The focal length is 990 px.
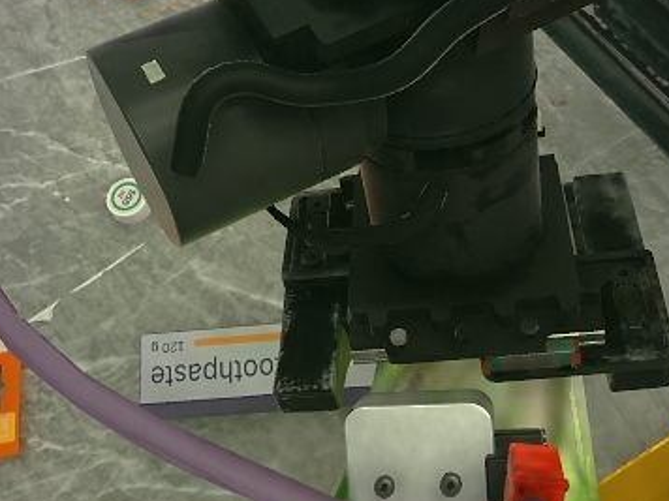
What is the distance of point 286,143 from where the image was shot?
9.76 inches

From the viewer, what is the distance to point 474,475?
0.27 m

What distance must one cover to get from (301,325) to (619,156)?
16.03 inches

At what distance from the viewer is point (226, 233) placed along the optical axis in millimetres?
712

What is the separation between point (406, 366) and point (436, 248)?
0.352ft

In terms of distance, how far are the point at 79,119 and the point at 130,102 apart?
1.843 feet

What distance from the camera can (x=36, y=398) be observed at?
2.244 feet

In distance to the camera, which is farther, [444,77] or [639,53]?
[639,53]

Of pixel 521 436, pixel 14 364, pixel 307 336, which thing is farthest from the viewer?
pixel 14 364

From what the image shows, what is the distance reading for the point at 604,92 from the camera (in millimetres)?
708

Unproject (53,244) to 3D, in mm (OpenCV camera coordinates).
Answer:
(-206, -4, 731)

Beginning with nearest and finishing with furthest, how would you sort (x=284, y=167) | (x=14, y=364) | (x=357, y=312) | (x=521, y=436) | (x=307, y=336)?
1. (x=284, y=167)
2. (x=521, y=436)
3. (x=357, y=312)
4. (x=307, y=336)
5. (x=14, y=364)

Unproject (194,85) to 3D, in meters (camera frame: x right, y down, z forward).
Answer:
(-0.032, -0.038, 0.229)

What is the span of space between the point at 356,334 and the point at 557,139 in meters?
0.42

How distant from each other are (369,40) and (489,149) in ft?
0.21

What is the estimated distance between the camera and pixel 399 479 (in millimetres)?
275

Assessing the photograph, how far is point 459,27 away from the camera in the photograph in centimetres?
21.4

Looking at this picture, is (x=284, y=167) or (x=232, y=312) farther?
(x=232, y=312)

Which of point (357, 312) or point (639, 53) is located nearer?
point (357, 312)

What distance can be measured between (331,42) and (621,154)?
1.652 ft

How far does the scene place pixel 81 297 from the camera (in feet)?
2.33

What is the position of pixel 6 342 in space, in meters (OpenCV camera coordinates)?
(-0.074, 0.021, 0.226)

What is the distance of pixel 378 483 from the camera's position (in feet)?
0.89
